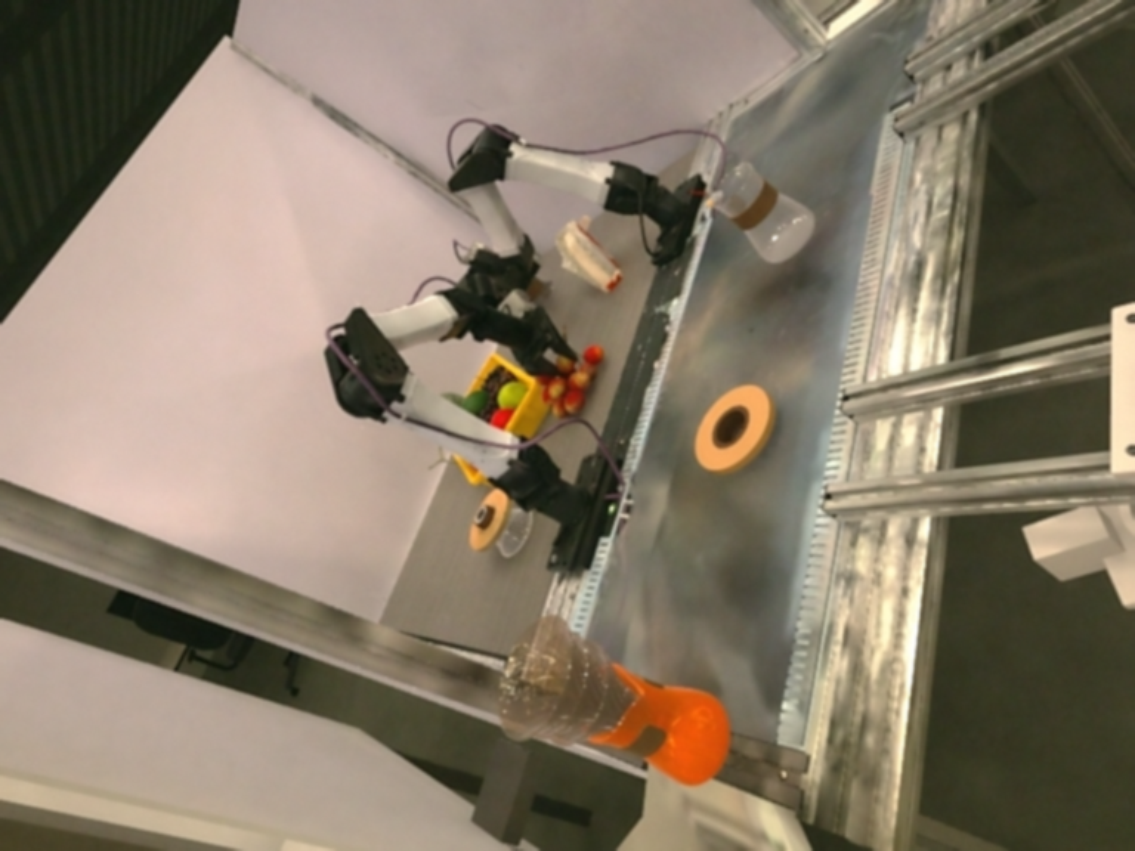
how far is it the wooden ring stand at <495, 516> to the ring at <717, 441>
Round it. 19 inches
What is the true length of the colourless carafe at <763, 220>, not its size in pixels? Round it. 6 inches
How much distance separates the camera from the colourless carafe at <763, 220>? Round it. 37 inches
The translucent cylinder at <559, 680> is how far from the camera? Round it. 26 inches
